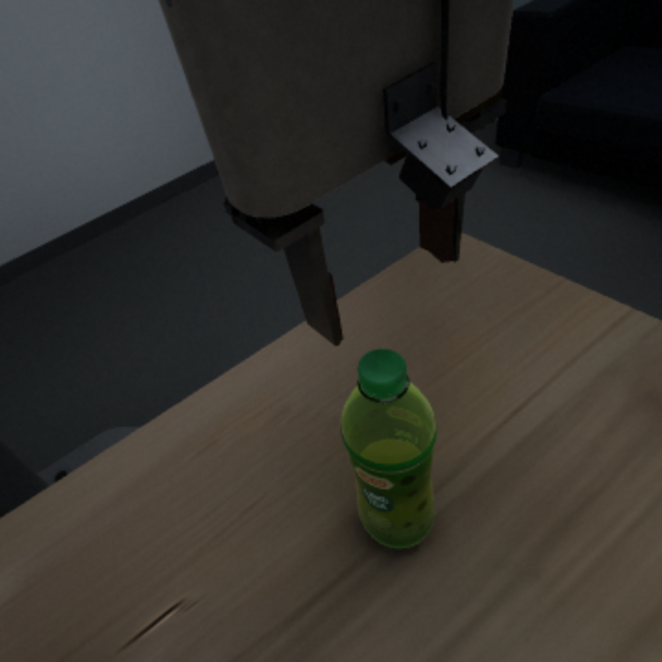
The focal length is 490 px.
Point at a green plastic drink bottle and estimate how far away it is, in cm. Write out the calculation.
Position in the image: (387, 510)
Edge pixels: (353, 467), (431, 458)
Apparent size = sqrt((431 - 353)^2 + (467 - 458)^2) = 79 px
Actual size: about 5.4 cm
Distance from the camera = focal length * actual size / apparent size = 490 * 5.4 / 79 = 33.5 cm
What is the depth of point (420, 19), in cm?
18.0
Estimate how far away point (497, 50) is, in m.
0.21
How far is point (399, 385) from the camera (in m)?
0.29
